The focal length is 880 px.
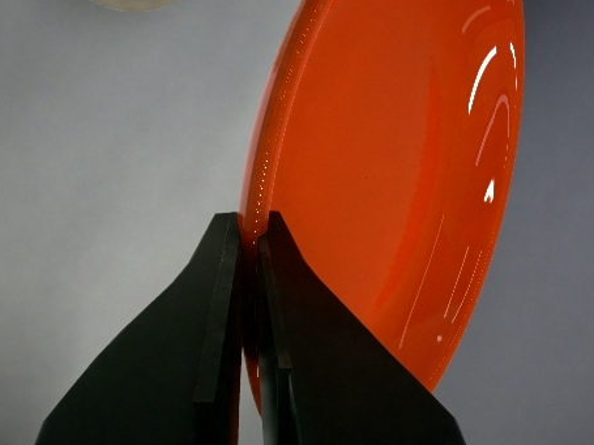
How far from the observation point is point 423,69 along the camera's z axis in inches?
9.99

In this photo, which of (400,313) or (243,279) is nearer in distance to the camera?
(243,279)

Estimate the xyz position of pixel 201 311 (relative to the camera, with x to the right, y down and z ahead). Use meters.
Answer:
(-0.015, 0.014, 0.141)

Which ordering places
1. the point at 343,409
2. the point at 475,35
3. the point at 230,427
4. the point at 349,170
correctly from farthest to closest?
the point at 475,35, the point at 349,170, the point at 230,427, the point at 343,409

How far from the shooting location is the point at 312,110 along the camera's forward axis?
0.205 meters

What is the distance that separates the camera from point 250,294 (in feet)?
0.556

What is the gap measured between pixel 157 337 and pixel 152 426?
2.2 cm

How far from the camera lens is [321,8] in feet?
0.550

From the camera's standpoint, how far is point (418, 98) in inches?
10.04

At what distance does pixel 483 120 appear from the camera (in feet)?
0.930

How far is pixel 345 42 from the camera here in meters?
0.211

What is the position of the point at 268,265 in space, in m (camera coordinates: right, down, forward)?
(-0.005, 0.008, 0.155)

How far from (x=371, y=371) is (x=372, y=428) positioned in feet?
0.043

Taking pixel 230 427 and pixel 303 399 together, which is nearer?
pixel 303 399

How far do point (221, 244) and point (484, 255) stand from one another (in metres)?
0.148

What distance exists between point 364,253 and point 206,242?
3.54 inches

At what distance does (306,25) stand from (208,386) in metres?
0.075

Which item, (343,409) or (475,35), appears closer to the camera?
(343,409)

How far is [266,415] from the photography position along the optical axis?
0.155m

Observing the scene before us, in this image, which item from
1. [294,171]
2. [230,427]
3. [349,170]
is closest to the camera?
[230,427]

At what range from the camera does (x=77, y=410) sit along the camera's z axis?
4.58 inches

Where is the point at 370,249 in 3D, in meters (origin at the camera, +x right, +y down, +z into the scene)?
(0.020, 0.008, 0.249)
